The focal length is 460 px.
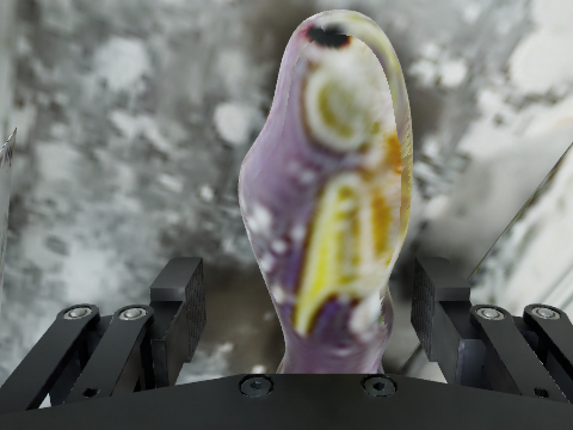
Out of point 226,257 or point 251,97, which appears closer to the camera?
point 251,97

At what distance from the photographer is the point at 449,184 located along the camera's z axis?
0.354ft

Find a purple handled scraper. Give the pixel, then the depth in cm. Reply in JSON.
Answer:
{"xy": [344, 206], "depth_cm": 8.3}

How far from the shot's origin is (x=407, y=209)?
8.8 cm

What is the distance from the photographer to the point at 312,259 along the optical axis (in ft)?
0.292

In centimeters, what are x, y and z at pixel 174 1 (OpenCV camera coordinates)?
(-2.2, -4.1, 9.0)

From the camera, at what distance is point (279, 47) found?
3.69 inches

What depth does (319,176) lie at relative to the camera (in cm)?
8.0

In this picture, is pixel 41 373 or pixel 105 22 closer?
pixel 41 373

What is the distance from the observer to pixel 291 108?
0.251ft

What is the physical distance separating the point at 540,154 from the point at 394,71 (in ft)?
0.164

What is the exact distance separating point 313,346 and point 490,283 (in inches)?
1.96

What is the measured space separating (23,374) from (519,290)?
10.3cm

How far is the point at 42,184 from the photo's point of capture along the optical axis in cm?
11.0

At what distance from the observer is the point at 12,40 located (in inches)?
3.72

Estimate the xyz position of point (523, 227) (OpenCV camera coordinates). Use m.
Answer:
(0.057, 0.003, 0.109)

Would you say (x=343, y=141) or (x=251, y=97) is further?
(x=251, y=97)
